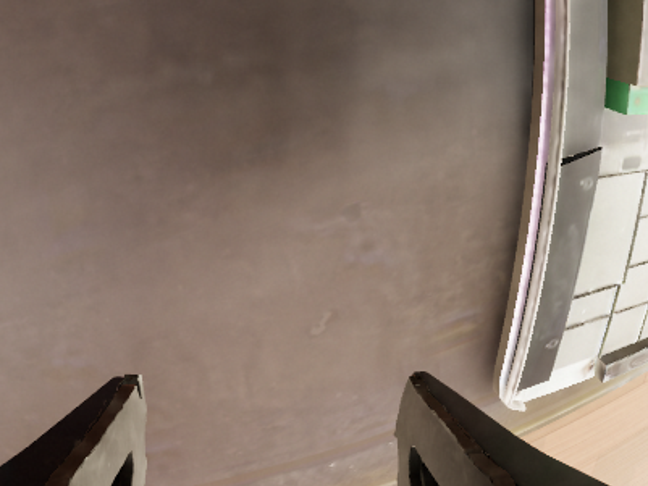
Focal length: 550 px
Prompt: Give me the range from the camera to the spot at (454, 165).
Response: 6.3 inches.

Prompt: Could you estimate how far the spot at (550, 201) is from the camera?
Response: 6.2 inches.

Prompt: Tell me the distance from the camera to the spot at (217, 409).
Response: 6.7 inches.

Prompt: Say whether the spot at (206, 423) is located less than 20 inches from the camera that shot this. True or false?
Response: True.

